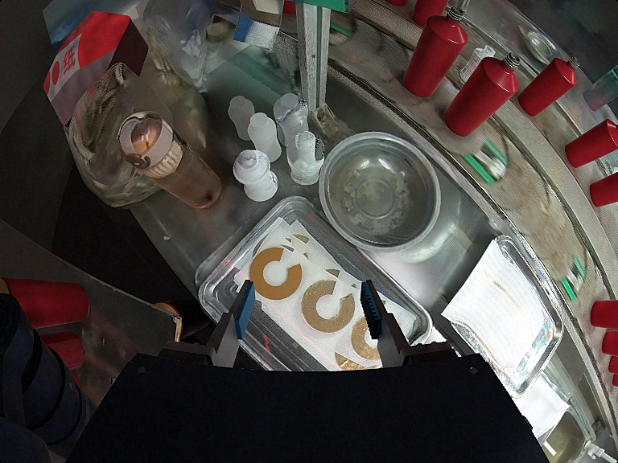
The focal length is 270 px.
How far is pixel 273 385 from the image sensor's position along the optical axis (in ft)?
0.288

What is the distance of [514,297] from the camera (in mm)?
380

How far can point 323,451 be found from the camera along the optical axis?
0.201ft

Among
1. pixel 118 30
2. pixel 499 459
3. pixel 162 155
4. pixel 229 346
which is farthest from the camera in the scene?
pixel 118 30

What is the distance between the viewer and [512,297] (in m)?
0.380

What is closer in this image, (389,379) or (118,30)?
(389,379)

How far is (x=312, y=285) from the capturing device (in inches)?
16.63

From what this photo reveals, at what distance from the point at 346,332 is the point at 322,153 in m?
0.283

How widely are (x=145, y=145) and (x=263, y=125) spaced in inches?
6.82

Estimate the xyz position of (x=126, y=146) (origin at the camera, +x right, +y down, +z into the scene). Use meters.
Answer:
(-0.193, -0.090, 0.225)

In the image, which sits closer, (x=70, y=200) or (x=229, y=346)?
(x=229, y=346)

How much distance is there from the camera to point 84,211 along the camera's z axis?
60.9cm

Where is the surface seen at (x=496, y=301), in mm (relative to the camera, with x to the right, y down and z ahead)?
(333, 125, 380)

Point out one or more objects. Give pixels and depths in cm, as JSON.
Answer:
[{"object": "white bottle", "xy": [257, 168], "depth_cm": 36.6}, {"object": "red bottle", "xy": [545, 94], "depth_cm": 38.3}, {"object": "metal tray", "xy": [216, 301], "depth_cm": 41.6}, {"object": "metal bowl", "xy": [378, 194], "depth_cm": 44.7}, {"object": "whitish bottle", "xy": [306, 172], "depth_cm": 39.9}, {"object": "brownish bottle", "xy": [159, 145], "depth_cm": 24.7}]

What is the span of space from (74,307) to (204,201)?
29.9cm

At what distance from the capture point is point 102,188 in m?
0.353

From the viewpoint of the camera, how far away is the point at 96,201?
0.612m

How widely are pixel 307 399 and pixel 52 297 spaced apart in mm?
431
